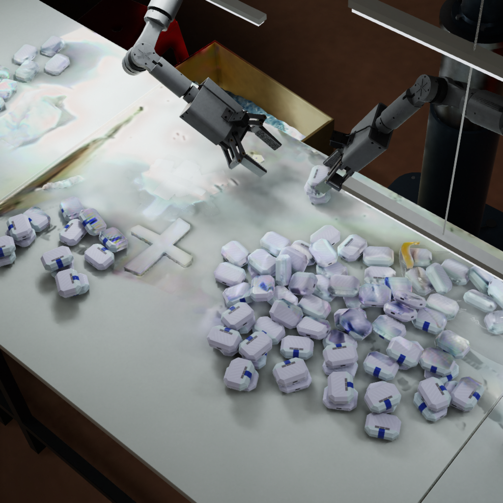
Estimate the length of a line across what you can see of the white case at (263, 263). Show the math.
Real size: about 5.8 cm
Opposite edges: (251, 253), (274, 272)
Size in the image = sqrt((274 - 251)^2 + (272 - 253)^2) = 30 px
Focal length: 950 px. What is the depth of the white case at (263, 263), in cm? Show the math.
Distance = focal length * real size / size in the image = 950 * 5.8 / 30 = 183.7 cm
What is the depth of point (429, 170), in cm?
208.0
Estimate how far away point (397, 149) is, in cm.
304.0
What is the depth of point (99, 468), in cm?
240.8
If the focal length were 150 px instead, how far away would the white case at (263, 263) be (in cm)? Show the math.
Distance = focal length * real size / size in the image = 150 * 5.8 / 30 = 29.0 cm
